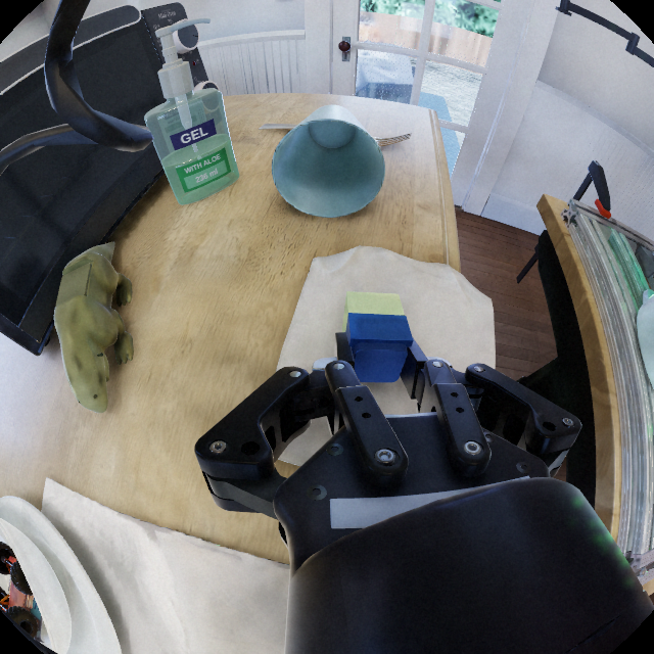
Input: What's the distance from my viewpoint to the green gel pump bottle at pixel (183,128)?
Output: Approx. 0.191 metres
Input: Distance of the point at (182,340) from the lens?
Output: Approx. 0.192 metres
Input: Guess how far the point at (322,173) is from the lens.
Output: Approx. 0.275 metres
